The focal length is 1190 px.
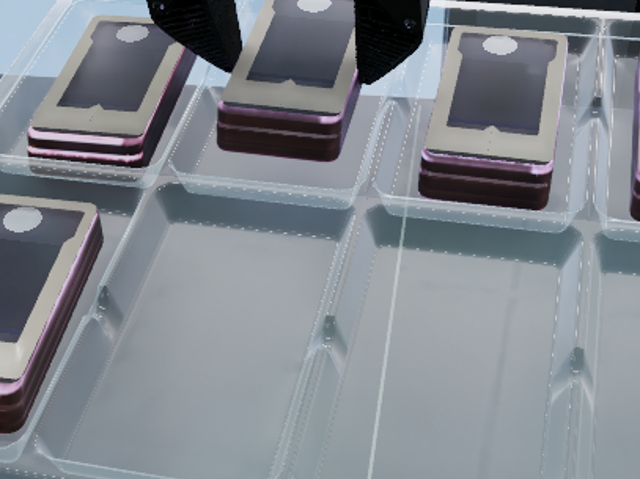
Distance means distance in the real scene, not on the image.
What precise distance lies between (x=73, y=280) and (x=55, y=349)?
2.8 cm

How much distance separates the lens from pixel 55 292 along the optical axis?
42.6cm

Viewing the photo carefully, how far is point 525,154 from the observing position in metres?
0.484

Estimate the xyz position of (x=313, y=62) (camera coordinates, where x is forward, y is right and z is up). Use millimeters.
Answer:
(513, -3, 75)

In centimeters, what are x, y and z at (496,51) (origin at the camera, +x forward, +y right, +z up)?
(54.3, 7.8, 8.4)

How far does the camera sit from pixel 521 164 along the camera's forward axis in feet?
1.579

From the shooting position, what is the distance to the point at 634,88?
0.544 metres

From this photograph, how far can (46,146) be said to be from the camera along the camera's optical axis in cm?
50.3

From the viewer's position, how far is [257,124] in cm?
48.6

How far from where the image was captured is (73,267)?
1.437ft

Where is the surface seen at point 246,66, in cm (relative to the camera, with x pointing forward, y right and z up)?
(50.8, -3.2, 7.3)

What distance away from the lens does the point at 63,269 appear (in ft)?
1.429

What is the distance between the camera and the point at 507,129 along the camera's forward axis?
0.500 m
